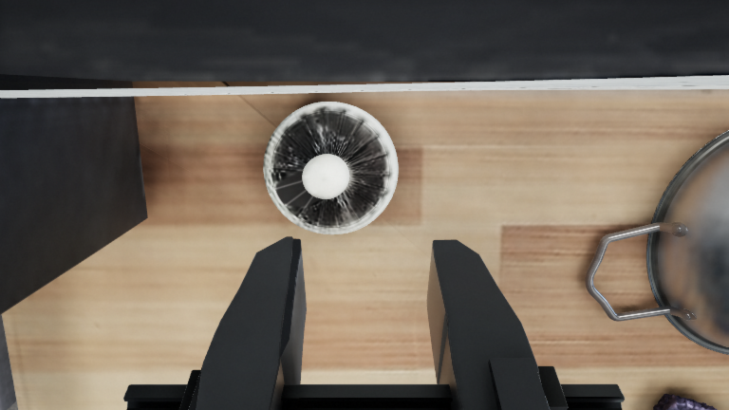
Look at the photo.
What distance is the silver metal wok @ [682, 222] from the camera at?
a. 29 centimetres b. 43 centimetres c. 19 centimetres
c.
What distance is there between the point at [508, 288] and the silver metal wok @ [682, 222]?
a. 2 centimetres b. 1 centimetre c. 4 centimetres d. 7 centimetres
d.
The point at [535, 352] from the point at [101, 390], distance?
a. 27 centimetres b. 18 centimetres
b.
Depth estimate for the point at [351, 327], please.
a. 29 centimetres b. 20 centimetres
b.
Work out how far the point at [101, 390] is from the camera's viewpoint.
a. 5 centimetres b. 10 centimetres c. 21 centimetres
c.
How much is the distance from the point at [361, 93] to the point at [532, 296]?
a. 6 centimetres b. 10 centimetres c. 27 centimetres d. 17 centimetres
b.
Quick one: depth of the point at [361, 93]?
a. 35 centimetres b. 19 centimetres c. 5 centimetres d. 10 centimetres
b.
